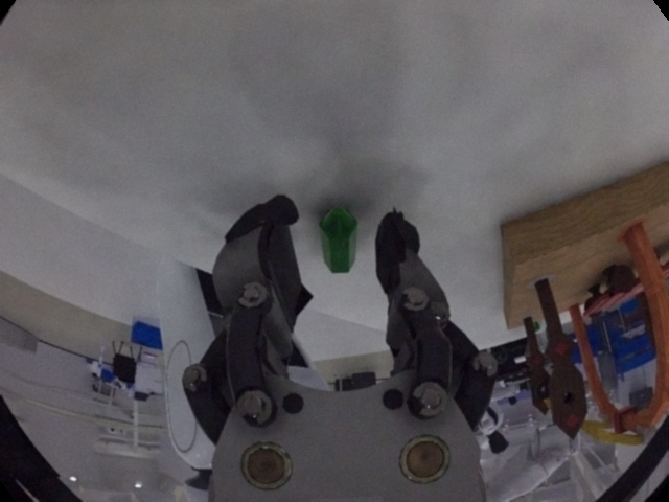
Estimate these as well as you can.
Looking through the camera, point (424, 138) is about 97 mm away.
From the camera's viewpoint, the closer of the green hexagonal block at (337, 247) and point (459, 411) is point (459, 411).
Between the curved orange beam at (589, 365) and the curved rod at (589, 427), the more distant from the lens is the curved orange beam.
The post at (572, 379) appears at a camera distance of 118 mm.
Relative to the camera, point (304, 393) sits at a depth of 66 mm.
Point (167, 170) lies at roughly 102 mm from the camera.
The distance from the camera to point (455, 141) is 98 mm.
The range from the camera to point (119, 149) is 87 mm.
